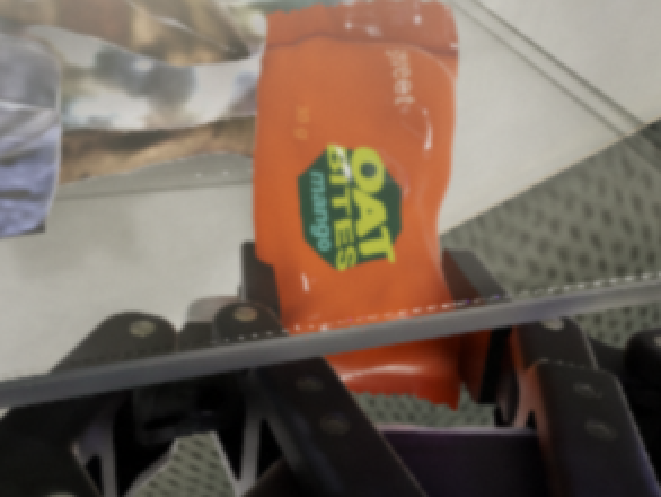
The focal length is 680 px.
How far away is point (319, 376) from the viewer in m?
0.098

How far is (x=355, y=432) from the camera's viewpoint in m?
0.087

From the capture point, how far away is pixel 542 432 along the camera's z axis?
0.320 feet

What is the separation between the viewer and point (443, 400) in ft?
0.519

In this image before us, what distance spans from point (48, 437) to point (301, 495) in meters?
0.034

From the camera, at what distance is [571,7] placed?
0.259 meters

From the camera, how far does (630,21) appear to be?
274 millimetres

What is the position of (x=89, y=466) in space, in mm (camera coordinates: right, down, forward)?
(-36, 33, 97)

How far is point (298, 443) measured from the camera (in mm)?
85

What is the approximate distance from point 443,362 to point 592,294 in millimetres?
69

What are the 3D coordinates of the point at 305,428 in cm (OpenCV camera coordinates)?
(-0.3, 2.3, 8.7)

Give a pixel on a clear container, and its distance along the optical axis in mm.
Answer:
(134,240), 79 mm

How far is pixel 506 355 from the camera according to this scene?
138 millimetres
